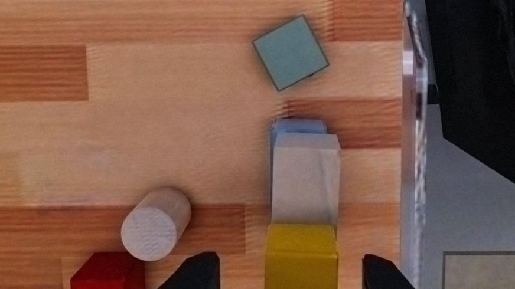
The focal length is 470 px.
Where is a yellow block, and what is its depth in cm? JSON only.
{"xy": [291, 279], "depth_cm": 17.9}
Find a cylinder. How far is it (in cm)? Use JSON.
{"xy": [170, 219], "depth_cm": 23.5}
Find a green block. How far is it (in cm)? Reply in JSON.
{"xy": [299, 58], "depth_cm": 22.9}
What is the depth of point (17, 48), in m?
0.256
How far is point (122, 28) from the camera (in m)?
0.255
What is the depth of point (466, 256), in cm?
81.7
